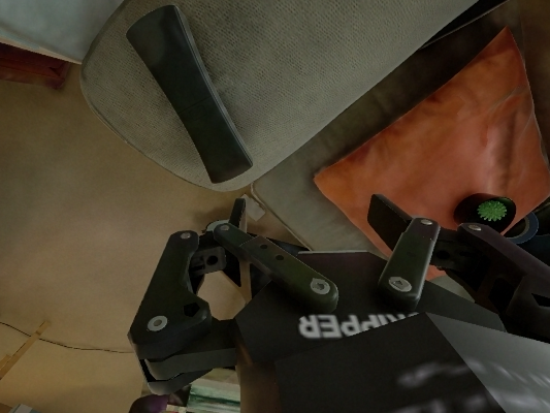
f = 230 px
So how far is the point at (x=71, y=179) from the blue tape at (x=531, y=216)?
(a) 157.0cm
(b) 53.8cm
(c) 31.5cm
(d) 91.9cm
(a) 157.0cm

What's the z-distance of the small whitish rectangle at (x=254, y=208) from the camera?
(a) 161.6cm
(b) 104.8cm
(b) 104.8cm

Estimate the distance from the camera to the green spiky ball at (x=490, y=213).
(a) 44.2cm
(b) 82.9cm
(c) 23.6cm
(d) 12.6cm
(a) 44.2cm

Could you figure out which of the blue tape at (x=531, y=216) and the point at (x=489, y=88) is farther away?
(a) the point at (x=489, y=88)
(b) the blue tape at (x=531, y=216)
(b) the blue tape at (x=531, y=216)

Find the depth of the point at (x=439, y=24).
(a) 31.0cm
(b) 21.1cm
(a) 31.0cm

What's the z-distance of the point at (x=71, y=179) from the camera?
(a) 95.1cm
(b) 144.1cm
(a) 95.1cm

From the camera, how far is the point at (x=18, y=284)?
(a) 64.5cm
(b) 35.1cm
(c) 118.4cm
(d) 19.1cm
(c) 118.4cm

